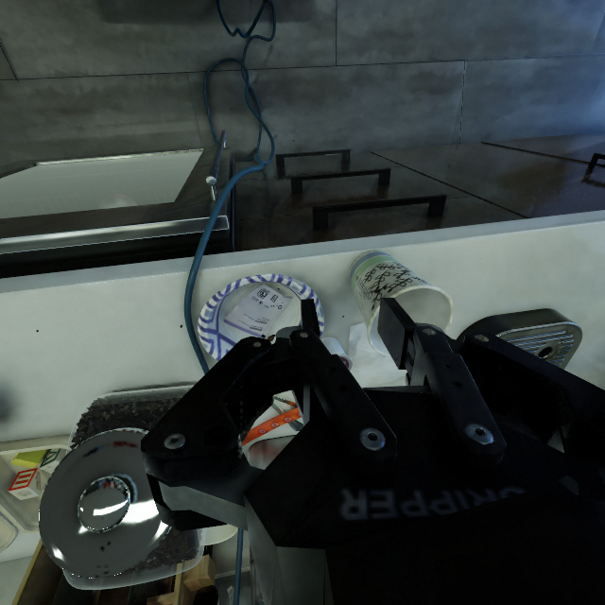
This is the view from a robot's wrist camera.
Operator: Which one is deeper in the image, the black coffee machine at x=531, y=319 or the cabinet door at x=553, y=181?
a. the cabinet door
b. the black coffee machine
Robot: a.
Operator: Check which of the spot at pixel x=410, y=104 and the blue cable at x=234, y=180 is farther from the camera.
a. the blue cable at x=234, y=180
b. the spot at pixel x=410, y=104
Robot: b.
Operator: Estimate how far from the lens the spot at pixel x=231, y=107 is.
a. 1002 millimeters
b. 1578 millimeters
Robot: a.
Operator: What's the straight distance from the spot at pixel x=410, y=104 over to the cabinet door at x=553, y=181?
a. 1218 millimeters
b. 639 millimeters
Robot: b.
Operator: Distance of the spot at pixel x=51, y=524 from the lens?
a. 514 millimeters
b. 295 millimeters
Robot: b.
Operator: What distance is the paper packet at x=251, y=318 from the camera at?
a. 182 millimeters
b. 400 millimeters
Robot: b.
